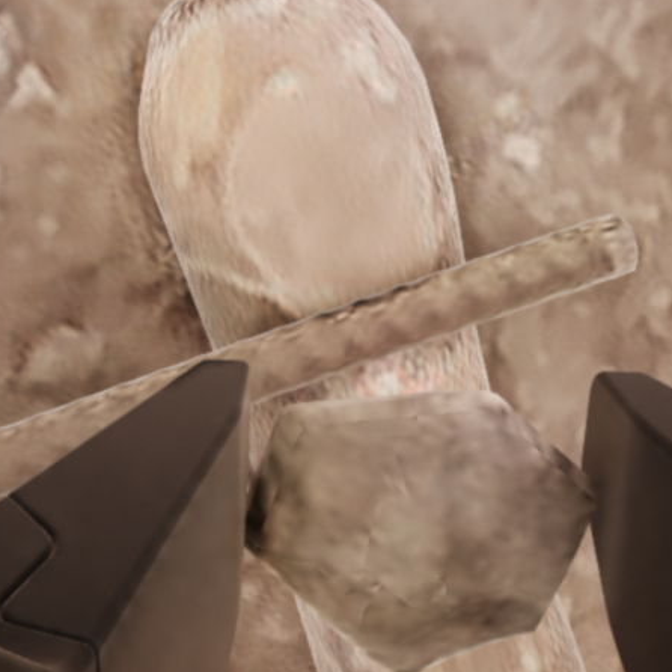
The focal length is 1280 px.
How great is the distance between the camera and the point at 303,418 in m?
0.102

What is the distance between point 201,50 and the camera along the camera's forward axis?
208 mm

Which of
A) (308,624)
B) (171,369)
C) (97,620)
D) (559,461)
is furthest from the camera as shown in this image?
(308,624)

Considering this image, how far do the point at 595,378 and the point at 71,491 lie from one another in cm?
4.9

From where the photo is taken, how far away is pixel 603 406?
0.105 metres

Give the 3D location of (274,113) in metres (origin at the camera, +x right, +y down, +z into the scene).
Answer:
(-0.010, -0.035, 0.203)

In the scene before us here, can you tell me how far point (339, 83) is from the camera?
0.205 meters

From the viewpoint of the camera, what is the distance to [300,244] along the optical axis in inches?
8.15

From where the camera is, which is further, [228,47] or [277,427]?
[228,47]

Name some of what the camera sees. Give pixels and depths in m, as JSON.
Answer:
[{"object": "long brown rod", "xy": [372, 332], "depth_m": 0.203}, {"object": "wooden pole", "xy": [332, 124], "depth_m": 0.204}, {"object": "tan stone", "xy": [347, 507], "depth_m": 0.103}]

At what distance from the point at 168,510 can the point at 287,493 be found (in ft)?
0.097

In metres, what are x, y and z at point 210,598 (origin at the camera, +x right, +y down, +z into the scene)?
(-0.009, 0.018, 0.088)

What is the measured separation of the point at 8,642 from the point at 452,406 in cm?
5.0

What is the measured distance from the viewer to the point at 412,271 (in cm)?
21.2

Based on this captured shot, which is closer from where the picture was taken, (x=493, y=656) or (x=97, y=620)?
(x=97, y=620)

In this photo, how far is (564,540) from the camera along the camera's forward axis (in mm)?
107

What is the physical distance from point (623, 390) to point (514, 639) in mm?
126

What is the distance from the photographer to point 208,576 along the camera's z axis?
0.284ft
